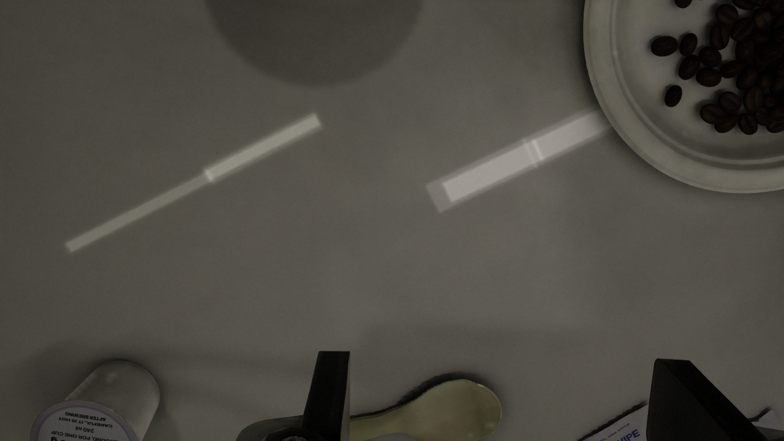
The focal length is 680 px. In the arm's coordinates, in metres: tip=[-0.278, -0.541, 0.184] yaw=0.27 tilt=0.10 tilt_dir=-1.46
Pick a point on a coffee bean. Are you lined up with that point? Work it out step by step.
Coffee bean: at (776, 127)
Where the gripper would land: (450, 197)
Gap right in the picture ≈ 0.139 m
Gap up in the picture ≈ 0.038 m
Picture right, in the arm's axes = (cos(yaw), sin(yaw)) = (cos(0.27), sin(0.27)) = (0.964, 0.267)
Picture up, in the arm's axes = (-sin(yaw), cos(yaw)) = (-0.267, 0.964)
Move = gap right × picture right + gap up × picture up = 0.139 × (0.964, 0.267) + 0.038 × (-0.267, 0.964) = (0.124, 0.074) m
New position = tip + move = (-0.278, -0.541) + (0.124, 0.074) = (-0.154, -0.467) m
Length of the move = √(0.124² + 0.074²) = 0.144 m
Lined up (within 0.02 m)? 0.144 ≥ 0.02, so no
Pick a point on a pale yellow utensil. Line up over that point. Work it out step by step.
Pale yellow utensil: at (479, 414)
Where the gripper would land: (450, 197)
Gap right in the picture ≈ 0.020 m
Gap up in the picture ≈ -0.114 m
Picture right, in the arm's axes = (cos(yaw), sin(yaw)) = (cos(0.27), sin(0.27)) = (0.964, 0.267)
Picture up, in the arm's axes = (-sin(yaw), cos(yaw)) = (-0.267, 0.964)
Move = gap right × picture right + gap up × picture up = 0.020 × (0.964, 0.267) + (-0.114) × (-0.267, 0.964) = (0.050, -0.105) m
New position = tip + move = (-0.278, -0.541) + (0.050, -0.105) = (-0.228, -0.646) m
Length of the move = √(0.050² + (-0.105)²) = 0.116 m
Lined up to begin with (within 0.02 m)? 0.116 ≥ 0.02, so no
